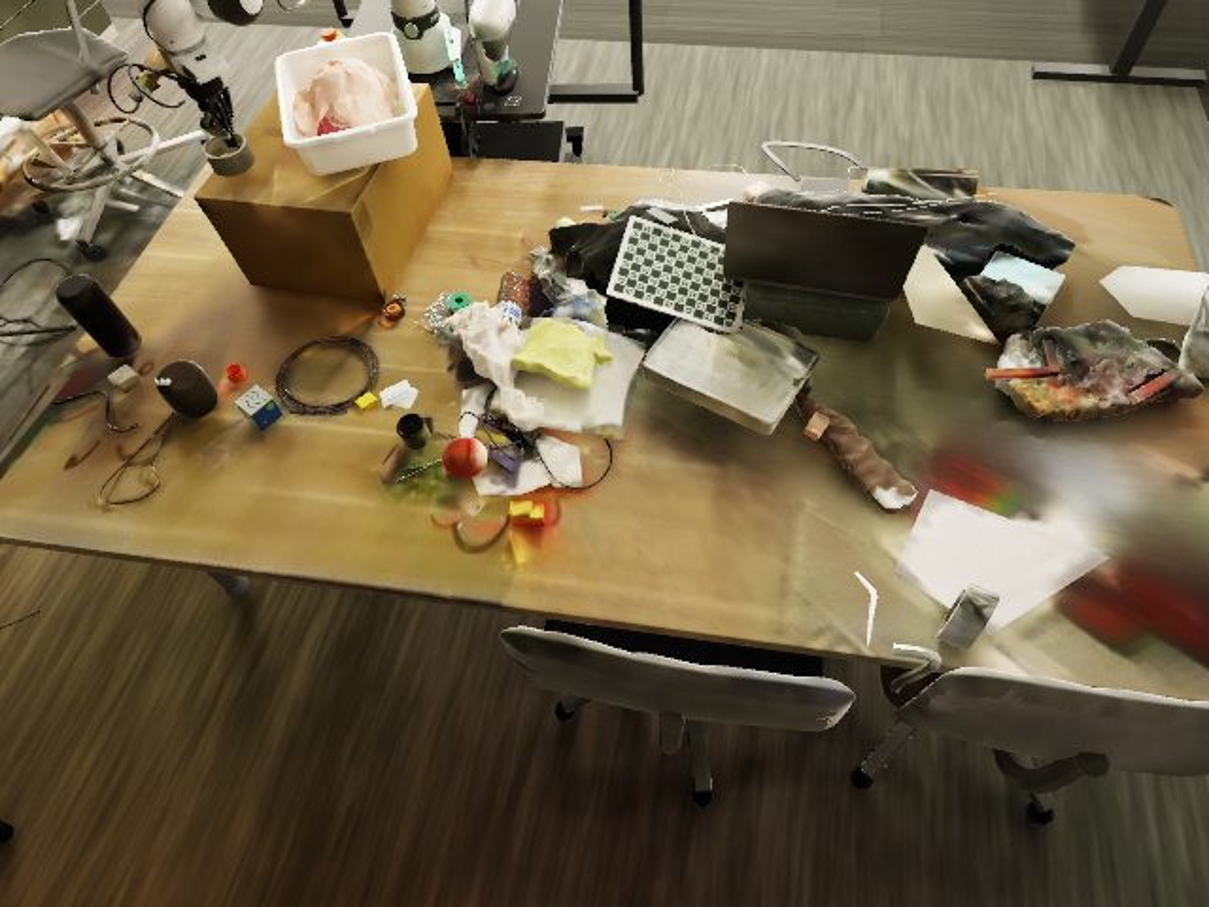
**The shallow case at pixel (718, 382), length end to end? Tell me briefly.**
0.29 metres, roughly.

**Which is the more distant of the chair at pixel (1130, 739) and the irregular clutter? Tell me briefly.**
The irregular clutter, I'd say.

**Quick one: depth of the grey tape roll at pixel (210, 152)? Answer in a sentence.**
The camera is 1.60 metres from the grey tape roll at pixel (210, 152).

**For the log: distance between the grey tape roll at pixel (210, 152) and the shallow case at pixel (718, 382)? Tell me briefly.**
~1.15 metres

